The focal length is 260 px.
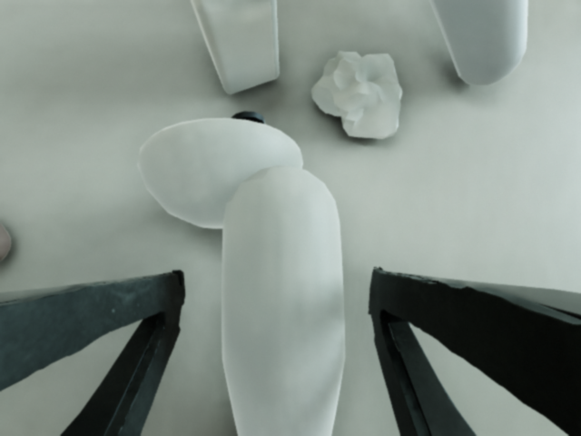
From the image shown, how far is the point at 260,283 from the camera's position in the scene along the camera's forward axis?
0.063 metres

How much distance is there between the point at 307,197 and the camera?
2.61 inches

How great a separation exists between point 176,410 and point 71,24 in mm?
197

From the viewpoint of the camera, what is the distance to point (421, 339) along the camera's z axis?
0.368 ft

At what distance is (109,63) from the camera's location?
13.7 cm

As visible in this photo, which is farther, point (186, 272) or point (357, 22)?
point (357, 22)

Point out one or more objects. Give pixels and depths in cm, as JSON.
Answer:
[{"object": "paper ball", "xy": [356, 90], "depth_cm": 11.2}, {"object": "white hand controller", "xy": [230, 154], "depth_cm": 7.0}]

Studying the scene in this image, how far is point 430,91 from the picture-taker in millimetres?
136

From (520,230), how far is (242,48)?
147 millimetres

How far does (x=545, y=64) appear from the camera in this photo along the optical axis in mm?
140

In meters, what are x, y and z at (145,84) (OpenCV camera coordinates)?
(-0.074, -0.068, 0.135)

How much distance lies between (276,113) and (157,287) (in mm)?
99

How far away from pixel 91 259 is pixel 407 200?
146 mm

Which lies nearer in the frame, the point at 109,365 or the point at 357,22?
the point at 109,365

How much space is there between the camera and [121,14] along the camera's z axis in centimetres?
14.3

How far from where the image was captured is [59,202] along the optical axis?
122 mm

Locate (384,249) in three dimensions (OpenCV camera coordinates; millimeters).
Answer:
(43, 14, 119)
